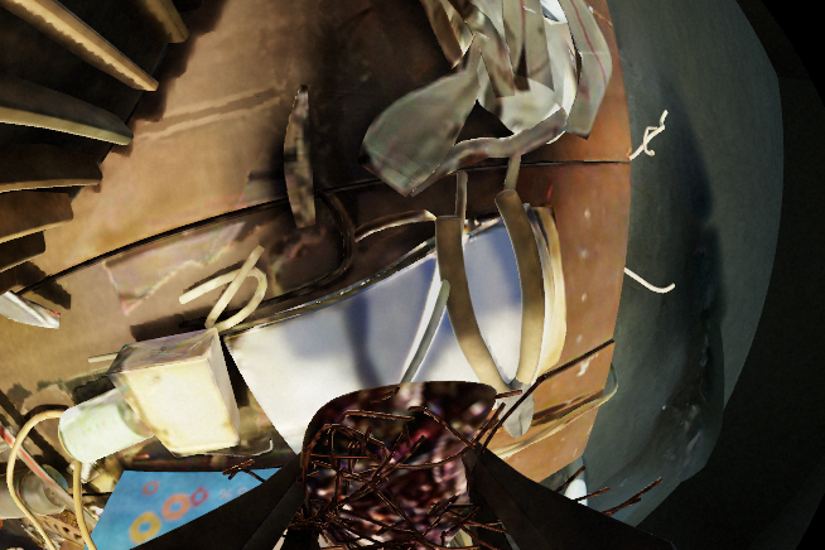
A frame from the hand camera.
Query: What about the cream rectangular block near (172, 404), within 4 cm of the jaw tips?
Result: no
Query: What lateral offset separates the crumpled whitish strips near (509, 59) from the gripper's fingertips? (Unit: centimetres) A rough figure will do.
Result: Probably 6 cm right.
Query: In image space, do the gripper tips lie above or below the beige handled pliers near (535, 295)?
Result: In the frame, the gripper tips are below the beige handled pliers near (535, 295).
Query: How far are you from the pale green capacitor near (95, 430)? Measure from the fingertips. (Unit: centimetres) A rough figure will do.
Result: 15 cm.
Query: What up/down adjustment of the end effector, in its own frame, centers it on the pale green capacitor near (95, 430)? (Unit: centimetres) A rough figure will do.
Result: Move 2 cm down.
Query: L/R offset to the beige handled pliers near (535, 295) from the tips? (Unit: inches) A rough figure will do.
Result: 3 in right, roughly.
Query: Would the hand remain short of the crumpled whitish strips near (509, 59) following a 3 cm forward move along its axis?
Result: yes
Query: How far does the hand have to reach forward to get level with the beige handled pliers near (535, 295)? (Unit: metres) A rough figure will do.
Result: Roughly 0.08 m.
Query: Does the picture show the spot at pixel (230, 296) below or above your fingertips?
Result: The spot at pixel (230, 296) appears above the fingertips in the picture.
